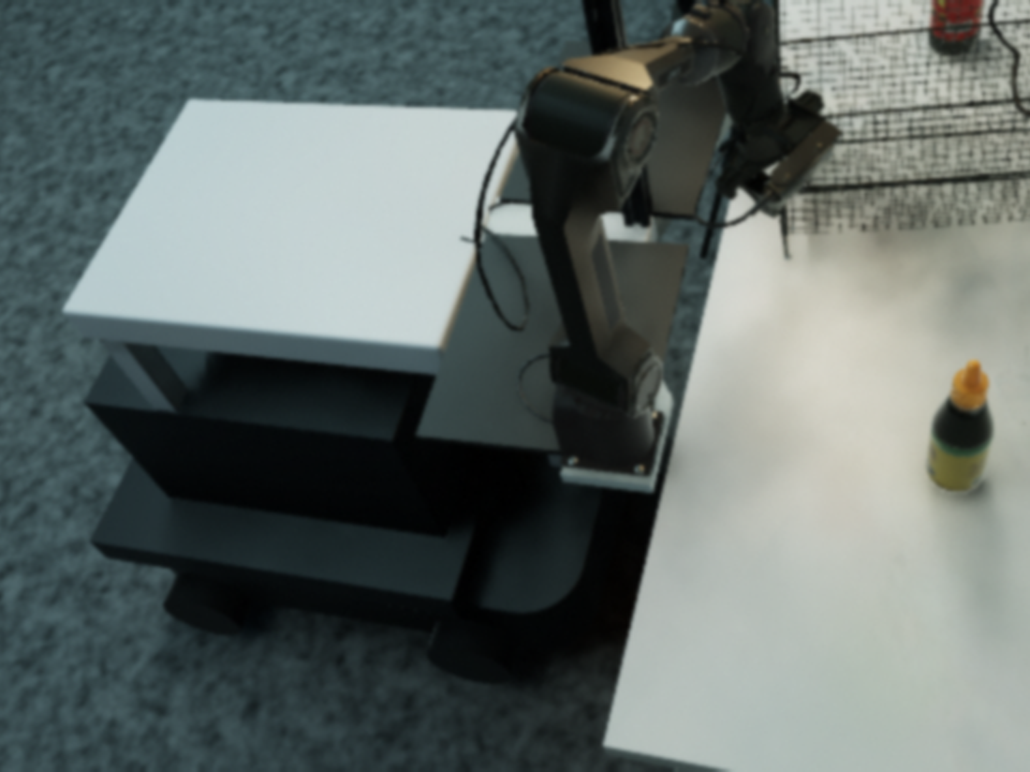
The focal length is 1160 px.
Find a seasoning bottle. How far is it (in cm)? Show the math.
Location: (973, 436)
Endpoints: (929, 439), (990, 449)
Size in pixels = √((990 - 929)² + (449 - 439)²) = 62 px
Real size ≈ 5.5 cm
Depth = focal length × real size / size in pixels = 1160 × 5.5 / 62 = 102.9 cm
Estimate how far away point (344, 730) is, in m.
1.905
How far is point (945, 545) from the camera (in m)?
1.104
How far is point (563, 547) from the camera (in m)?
1.807
